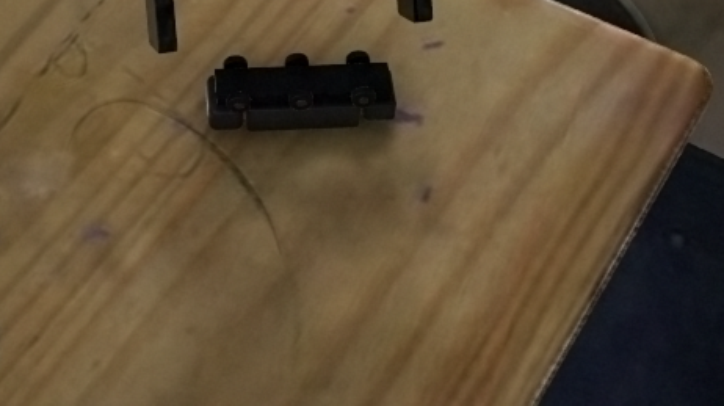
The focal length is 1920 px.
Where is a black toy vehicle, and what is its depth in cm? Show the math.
Location: (339, 104)
Opposite edges: (206, 95), (393, 87)
Size in pixels = sqrt((393 - 206)^2 + (95 - 87)^2) = 187 px
Real size ≈ 6.9 cm
Depth = focal length * real size / size in pixels = 1920 * 6.9 / 187 = 70.8 cm
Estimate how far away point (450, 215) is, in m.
0.690
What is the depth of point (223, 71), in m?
0.714
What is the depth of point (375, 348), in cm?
65.0
